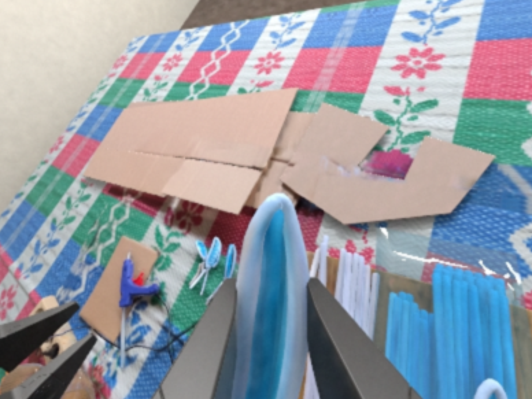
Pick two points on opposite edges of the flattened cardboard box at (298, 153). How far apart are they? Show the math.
Physical span ≈ 114.0 cm
Edge pixels: (105, 136), (485, 171)
Apparent span = √((485 - 105)² + (171 - 136)²) = 382 px
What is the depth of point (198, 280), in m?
0.581
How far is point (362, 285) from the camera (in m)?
0.236
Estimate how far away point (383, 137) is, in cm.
58.2
